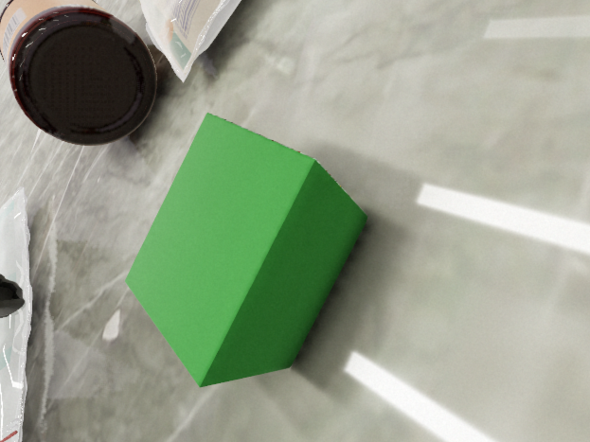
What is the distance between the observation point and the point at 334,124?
113mm

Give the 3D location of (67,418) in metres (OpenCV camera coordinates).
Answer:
(-0.067, 0.059, 0.160)

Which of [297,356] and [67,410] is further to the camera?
[67,410]

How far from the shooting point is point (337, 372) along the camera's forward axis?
9.0cm

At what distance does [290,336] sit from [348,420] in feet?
0.057

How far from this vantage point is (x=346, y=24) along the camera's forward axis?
0.121 m

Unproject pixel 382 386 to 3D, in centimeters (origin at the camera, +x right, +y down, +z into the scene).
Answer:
(1.4, 2.6, 8.3)

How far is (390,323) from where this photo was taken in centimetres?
8.5

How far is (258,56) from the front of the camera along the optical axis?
0.480 feet

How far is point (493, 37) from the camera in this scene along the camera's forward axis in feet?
0.292

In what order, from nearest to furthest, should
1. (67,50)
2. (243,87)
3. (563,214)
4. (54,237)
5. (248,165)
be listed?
1. (563,214)
2. (248,165)
3. (243,87)
4. (67,50)
5. (54,237)

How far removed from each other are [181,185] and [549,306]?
0.072 meters

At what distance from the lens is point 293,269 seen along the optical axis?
0.086m

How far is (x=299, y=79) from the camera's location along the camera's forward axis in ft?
0.419

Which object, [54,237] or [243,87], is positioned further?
[54,237]

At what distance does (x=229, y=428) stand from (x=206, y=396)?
0.011 m

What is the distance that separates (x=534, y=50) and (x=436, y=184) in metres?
0.025
